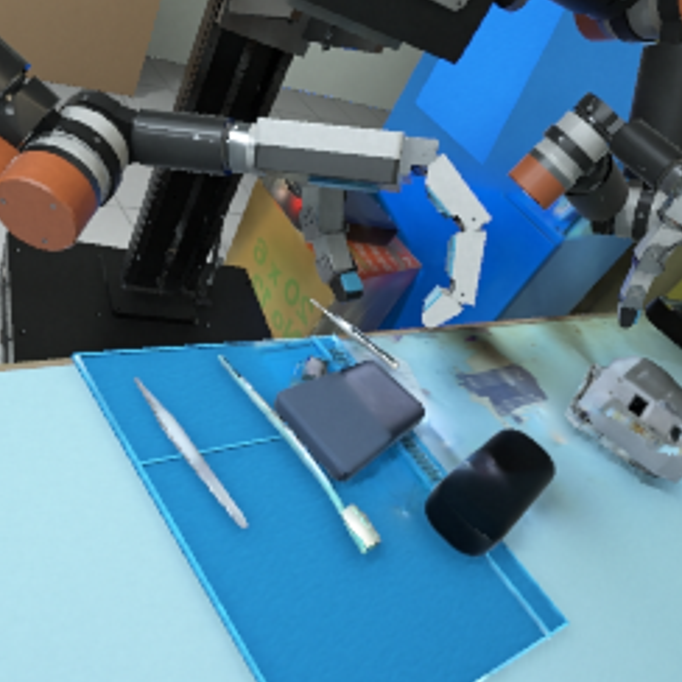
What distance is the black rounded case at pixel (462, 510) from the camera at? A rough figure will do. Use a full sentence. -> The black rounded case at pixel (462, 510) appears at a camera distance of 18 in.
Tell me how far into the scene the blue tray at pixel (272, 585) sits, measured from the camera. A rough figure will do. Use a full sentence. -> Seen from the camera, the blue tray at pixel (272, 585) lies at a depth of 15 in.
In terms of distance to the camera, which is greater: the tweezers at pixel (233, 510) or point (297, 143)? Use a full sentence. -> Between the tweezers at pixel (233, 510) and point (297, 143), the greater distance from the camera belongs to point (297, 143).
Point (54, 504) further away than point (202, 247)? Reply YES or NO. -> NO
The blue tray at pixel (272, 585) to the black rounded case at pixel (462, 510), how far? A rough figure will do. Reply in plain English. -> Straight-line distance, the blue tray at pixel (272, 585) to the black rounded case at pixel (462, 510): 6 in.
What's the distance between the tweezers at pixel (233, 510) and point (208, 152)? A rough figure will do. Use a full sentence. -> Measured point to point, the tweezers at pixel (233, 510) and point (208, 152) are 12 in apart.
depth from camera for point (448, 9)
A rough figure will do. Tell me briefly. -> The picture puts point (448, 9) at a depth of 30 in.
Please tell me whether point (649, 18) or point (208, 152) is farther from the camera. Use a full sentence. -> Of point (649, 18) and point (208, 152), the more remote from the camera is point (649, 18).
